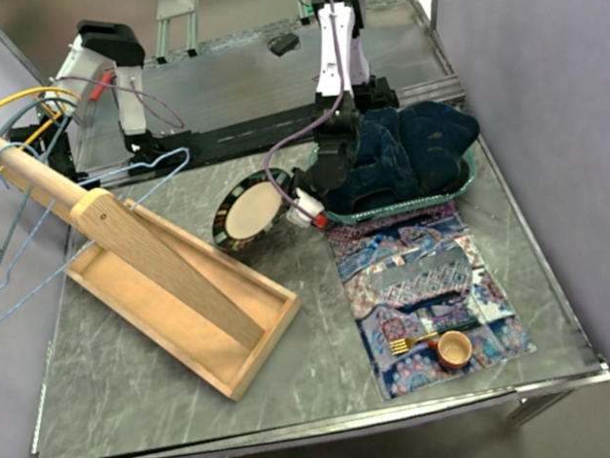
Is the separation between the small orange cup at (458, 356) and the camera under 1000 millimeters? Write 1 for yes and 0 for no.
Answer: 1
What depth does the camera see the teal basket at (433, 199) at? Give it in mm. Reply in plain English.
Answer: It's about 931 millimeters away.
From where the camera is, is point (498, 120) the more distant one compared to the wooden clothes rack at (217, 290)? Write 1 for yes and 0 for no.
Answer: 1
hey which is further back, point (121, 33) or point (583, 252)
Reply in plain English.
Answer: Point (121, 33) is the more distant one.
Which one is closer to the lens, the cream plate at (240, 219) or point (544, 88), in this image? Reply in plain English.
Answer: Point (544, 88).
